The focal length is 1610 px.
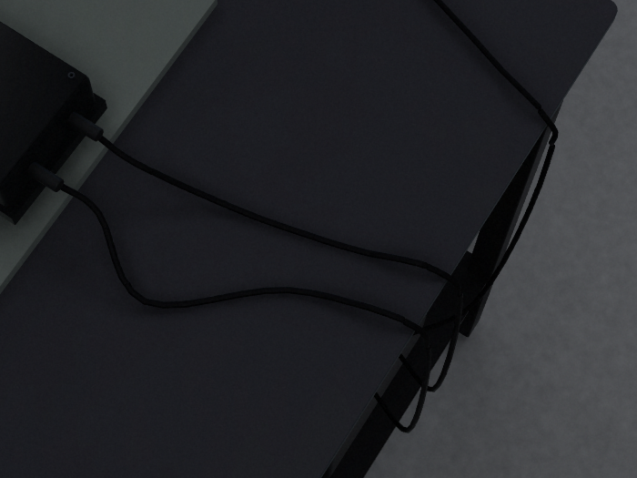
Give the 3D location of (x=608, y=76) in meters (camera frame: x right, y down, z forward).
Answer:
(0.329, -0.184, 1.826)

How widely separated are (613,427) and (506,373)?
124 mm

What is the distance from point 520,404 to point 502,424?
1.16 inches

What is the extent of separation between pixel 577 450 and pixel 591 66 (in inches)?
17.60

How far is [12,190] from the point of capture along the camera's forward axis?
965 millimetres

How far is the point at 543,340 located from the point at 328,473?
14.28 inches

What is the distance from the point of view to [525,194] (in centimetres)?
137.1

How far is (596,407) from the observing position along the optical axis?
5.533ft

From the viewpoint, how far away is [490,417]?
5.510ft

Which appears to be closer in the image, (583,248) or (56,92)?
(56,92)

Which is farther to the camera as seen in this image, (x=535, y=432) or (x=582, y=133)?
(x=582, y=133)

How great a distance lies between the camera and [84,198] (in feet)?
3.24

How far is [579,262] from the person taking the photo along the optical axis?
5.721 feet

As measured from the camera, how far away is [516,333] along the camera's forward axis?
1.71m

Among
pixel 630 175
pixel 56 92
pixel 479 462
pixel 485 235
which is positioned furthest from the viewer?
pixel 630 175

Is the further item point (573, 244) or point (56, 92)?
point (573, 244)

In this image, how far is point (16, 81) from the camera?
0.97 m

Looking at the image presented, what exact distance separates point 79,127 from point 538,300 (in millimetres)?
852

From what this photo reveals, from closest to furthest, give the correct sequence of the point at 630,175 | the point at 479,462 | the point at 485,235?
the point at 485,235
the point at 479,462
the point at 630,175

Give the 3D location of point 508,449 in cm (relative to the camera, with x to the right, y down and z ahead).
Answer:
(19.6, 21.8, 166.8)

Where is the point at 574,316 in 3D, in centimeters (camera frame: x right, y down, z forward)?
(27.4, 8.3, 172.2)

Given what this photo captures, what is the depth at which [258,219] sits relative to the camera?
102.3cm

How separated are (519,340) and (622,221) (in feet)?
0.60
